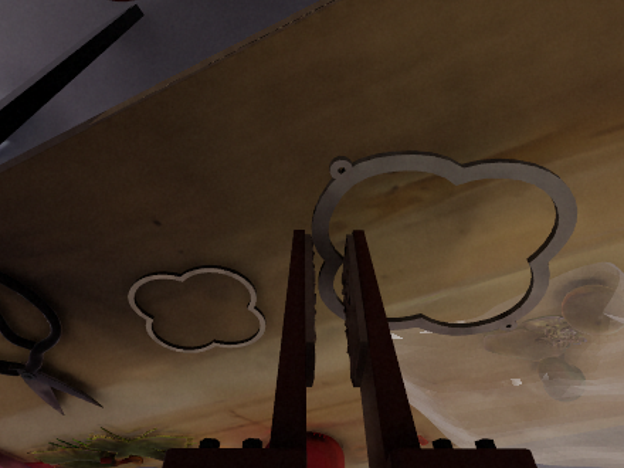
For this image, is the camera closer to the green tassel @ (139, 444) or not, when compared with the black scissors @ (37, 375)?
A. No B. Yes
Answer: A
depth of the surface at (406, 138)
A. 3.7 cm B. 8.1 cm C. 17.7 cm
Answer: C
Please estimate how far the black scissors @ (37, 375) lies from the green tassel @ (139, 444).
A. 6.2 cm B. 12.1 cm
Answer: B
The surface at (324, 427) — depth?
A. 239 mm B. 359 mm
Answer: B
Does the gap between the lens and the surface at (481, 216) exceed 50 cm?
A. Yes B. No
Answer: B
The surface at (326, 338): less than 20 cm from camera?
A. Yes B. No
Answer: B
